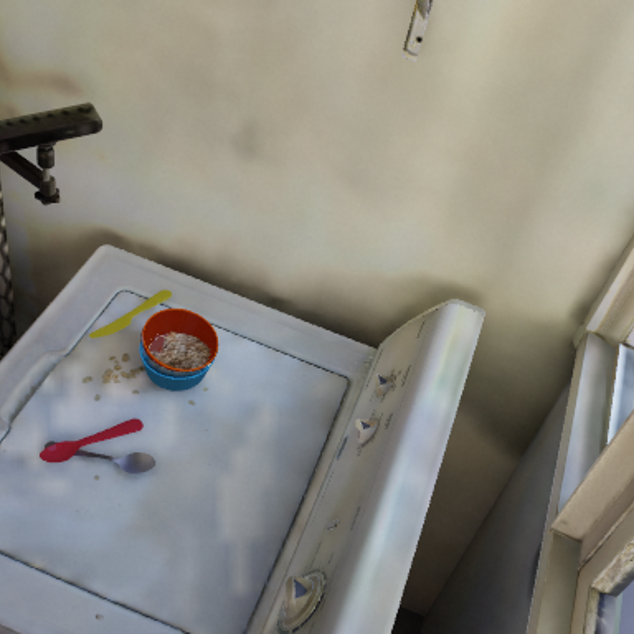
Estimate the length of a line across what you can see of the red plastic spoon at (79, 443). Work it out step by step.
Physical size ≈ 15.3 cm
Opposite edges: (42, 459), (140, 419)
Size in the image = √((140 - 42)² + (459 - 419)²) = 106 px
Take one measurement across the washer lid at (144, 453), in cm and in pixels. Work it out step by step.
Physical size ≈ 44.2 cm
Opposite edges: (26, 403), (293, 517)
Size in the image = √((293 - 26)² + (517 - 403)²) = 290 px
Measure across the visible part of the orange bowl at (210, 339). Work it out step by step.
Physical size ≈ 11.7 cm
Opposite edges: (144, 340), (217, 340)
Size in the image = 217 - 144 = 73 px
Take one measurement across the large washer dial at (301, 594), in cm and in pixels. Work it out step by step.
Physical size ≈ 5.5 cm
Opposite edges: (297, 622), (304, 577)
Size in the image = √((304 - 297)² + (622 - 577)²) = 46 px
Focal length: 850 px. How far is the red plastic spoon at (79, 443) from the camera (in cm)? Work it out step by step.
Distance from the camera = focal length · physical size / size in the image = 850 · 15.3 / 106 = 122.7 cm
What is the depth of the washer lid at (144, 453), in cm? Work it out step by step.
Distance from the camera = focal length · physical size / size in the image = 850 · 44.2 / 290 = 129.6 cm
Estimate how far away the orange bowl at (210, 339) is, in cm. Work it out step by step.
Distance from the camera = focal length · physical size / size in the image = 850 · 11.7 / 73 = 136.2 cm
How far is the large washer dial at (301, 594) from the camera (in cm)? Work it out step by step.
Distance from the camera = focal length · physical size / size in the image = 850 · 5.5 / 46 = 101.6 cm
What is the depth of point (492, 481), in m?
1.736
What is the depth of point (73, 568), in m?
1.135
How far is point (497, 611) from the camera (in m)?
1.356
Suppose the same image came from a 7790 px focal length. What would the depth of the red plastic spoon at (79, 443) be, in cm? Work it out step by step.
Distance from the camera = focal length · physical size / size in the image = 7790 · 15.3 / 106 = 1124.4 cm
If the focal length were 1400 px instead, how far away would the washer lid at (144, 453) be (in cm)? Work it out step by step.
Distance from the camera = focal length · physical size / size in the image = 1400 · 44.2 / 290 = 213.4 cm
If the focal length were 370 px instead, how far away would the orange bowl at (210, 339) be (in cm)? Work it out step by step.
Distance from the camera = focal length · physical size / size in the image = 370 · 11.7 / 73 = 59.3 cm
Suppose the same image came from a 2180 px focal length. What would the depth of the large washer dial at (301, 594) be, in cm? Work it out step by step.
Distance from the camera = focal length · physical size / size in the image = 2180 · 5.5 / 46 = 260.7 cm
